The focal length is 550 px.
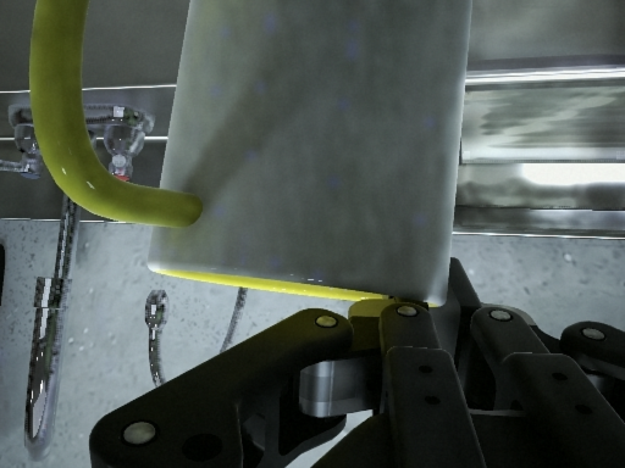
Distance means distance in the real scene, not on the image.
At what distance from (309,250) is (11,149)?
684 mm

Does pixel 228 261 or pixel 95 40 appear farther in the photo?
pixel 95 40

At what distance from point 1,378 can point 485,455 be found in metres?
0.698

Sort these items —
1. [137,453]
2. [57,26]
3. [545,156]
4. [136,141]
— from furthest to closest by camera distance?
1. [136,141]
2. [545,156]
3. [57,26]
4. [137,453]

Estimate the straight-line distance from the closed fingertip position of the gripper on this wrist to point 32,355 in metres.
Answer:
0.285

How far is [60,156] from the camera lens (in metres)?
0.103

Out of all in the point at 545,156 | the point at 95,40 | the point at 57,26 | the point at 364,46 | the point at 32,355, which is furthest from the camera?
the point at 95,40

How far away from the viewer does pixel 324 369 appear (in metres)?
0.117

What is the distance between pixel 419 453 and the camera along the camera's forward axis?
0.247 ft

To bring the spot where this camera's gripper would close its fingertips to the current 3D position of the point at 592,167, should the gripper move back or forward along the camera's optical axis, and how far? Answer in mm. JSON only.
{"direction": "forward", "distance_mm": 266}

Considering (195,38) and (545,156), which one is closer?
(195,38)

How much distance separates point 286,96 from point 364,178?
25mm

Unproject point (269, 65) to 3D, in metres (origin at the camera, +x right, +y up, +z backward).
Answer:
(-0.010, 0.038, -0.124)

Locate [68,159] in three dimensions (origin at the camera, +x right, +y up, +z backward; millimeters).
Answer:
(-45, 14, -103)

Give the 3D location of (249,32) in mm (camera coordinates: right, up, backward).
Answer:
(-14, 47, -127)

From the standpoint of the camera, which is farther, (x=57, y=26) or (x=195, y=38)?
(x=195, y=38)

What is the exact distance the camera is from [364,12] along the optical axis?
12.5 centimetres

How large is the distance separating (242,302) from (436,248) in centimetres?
36.1

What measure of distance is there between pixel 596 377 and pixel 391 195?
2.26 inches

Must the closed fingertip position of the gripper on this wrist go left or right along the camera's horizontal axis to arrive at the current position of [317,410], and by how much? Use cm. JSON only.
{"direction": "left", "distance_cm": 3.2}

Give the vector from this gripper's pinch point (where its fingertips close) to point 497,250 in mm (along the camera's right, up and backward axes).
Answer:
(144, 0, -359)

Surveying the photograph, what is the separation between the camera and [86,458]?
1.993 ft

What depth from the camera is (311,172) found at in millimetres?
119

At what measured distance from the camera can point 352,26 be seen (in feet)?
0.407

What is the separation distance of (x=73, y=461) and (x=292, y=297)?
30.8 cm

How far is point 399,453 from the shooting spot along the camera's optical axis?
0.077 m

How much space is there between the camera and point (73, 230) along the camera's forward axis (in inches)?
21.74
